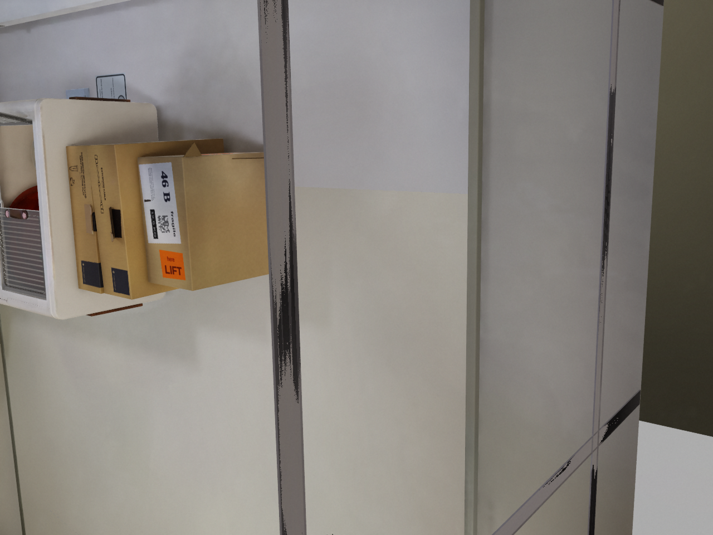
### What's the distance to the surface at 115,274 from the camera position?
Options: 1.5m | 2.4m | 3.8m
1.5m

### Need depth of the brown cardboard box seen at 118,211 from the camera.
Options: 14.6m | 3.1m | 6.7m | 1.4m
1.4m

### distance camera the surface at 345,479
Options: 2.6m | 1.6m
1.6m

### The surface at 372,174 is how far from the camera?
Options: 0.7m | 0.5m | 1.0m | 1.4m
1.4m

### Report the depth value at the surface at 142,190.
Options: 1.4m | 0.7m
1.4m

### Work out how far the surface at 240,342 is from the camera's viewpoint.
Options: 3.1m | 1.7m | 0.5m | 0.9m
1.7m

### What is the distance between the surface at 345,479 and the brown cardboard box seen at 118,211, measured point to point?
Options: 0.7m | 0.4m
0.7m

### does the surface at 47,397 sit further than 5.3m away from the lens
Options: No | Yes
No

